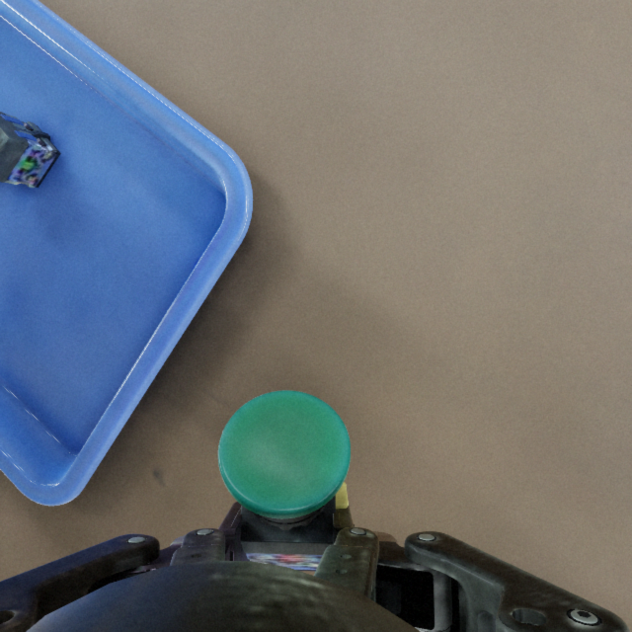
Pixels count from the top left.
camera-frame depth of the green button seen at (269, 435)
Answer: ~13.8 cm
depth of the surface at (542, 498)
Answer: ~24.4 cm
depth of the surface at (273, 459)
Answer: ~13.3 cm
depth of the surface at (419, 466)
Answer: ~26.4 cm
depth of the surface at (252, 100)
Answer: ~27.7 cm
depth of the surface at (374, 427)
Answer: ~27.0 cm
